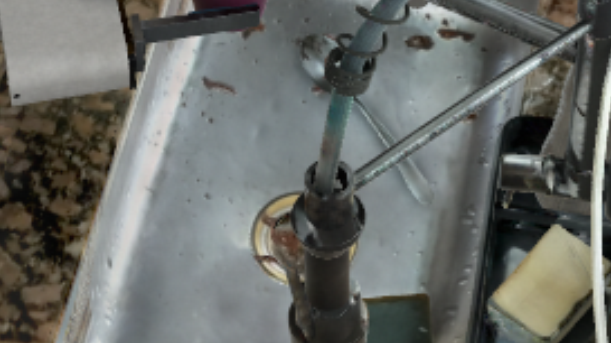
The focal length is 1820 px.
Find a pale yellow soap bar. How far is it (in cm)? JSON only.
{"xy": [551, 303], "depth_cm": 135.1}
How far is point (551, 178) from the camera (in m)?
1.228
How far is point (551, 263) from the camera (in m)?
1.369
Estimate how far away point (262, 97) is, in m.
1.645
